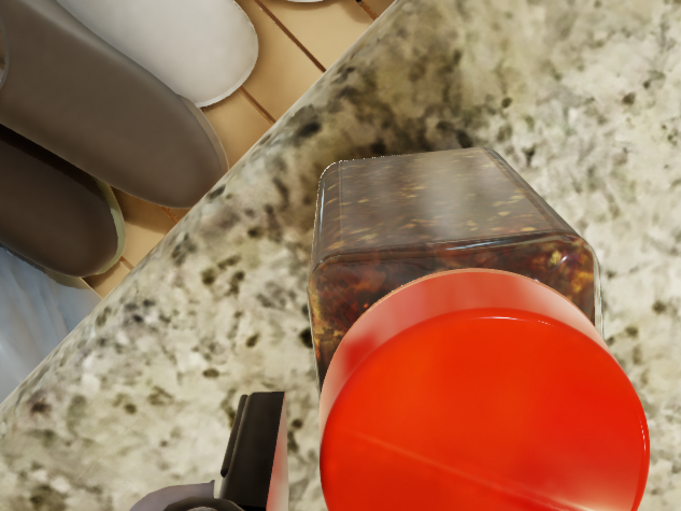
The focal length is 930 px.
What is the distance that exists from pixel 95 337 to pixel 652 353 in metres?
0.183

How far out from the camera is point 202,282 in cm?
29.8

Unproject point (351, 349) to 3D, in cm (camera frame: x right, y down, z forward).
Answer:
(0.2, 1.6, 15.9)

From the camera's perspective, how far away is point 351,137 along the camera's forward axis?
28.6cm

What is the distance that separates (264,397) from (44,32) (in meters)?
0.465

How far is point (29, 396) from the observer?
31.5 centimetres

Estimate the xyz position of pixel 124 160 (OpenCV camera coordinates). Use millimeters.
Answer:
(-137, -60, 594)

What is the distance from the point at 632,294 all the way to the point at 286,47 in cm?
42.5

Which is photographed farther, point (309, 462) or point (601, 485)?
point (309, 462)

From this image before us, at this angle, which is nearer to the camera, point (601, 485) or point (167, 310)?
point (601, 485)

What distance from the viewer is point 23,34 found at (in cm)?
54.4

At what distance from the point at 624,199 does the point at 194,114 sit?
427 millimetres

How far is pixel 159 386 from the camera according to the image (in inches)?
12.12

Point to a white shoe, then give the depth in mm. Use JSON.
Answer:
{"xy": [189, 32], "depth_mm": 627}

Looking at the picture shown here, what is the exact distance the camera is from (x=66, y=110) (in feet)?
1.831

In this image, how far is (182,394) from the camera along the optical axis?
309mm

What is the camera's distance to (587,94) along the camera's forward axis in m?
0.282

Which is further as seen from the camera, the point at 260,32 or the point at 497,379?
the point at 260,32
